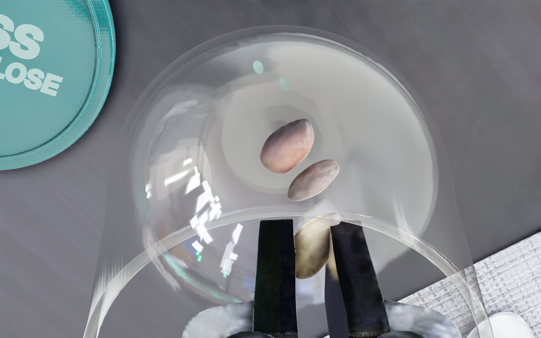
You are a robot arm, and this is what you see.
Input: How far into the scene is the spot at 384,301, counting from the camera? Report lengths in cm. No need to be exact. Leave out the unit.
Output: 11
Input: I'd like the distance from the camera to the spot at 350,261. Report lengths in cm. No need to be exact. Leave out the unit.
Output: 12
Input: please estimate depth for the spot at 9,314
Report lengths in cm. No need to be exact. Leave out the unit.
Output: 24
